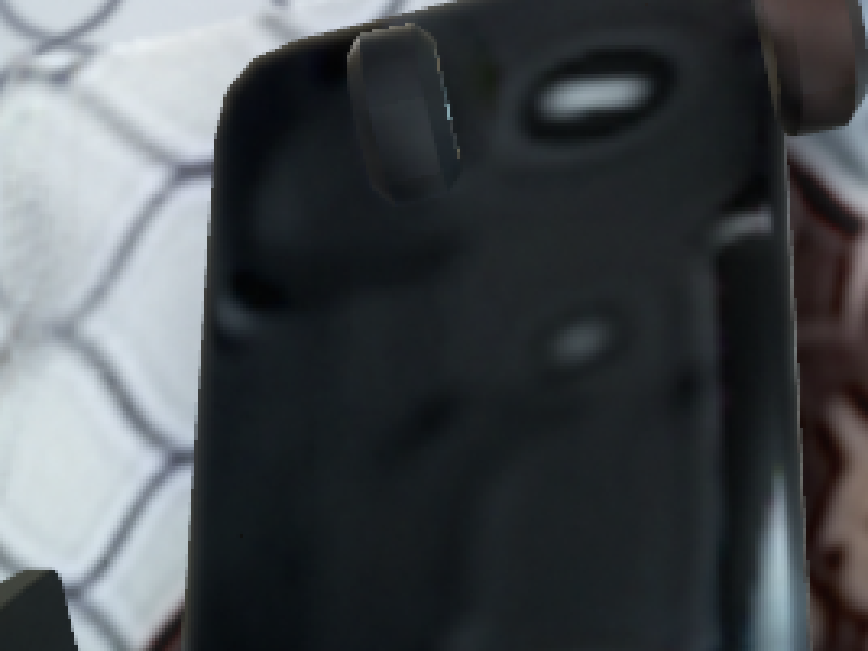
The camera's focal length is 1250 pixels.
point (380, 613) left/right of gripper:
Left.
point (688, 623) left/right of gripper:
Right.
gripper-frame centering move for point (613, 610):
Aligning the claw with point (613, 610) in the gripper's own frame takes 0.5 cm right and 1.5 cm down.
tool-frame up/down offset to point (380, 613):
The gripper should go 1.5 cm down.
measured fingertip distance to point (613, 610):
1 inch.
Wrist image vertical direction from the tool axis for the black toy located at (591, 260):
Up.
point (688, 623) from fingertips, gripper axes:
Shift 1.3 cm right, 1.6 cm down and 1.7 cm forward.
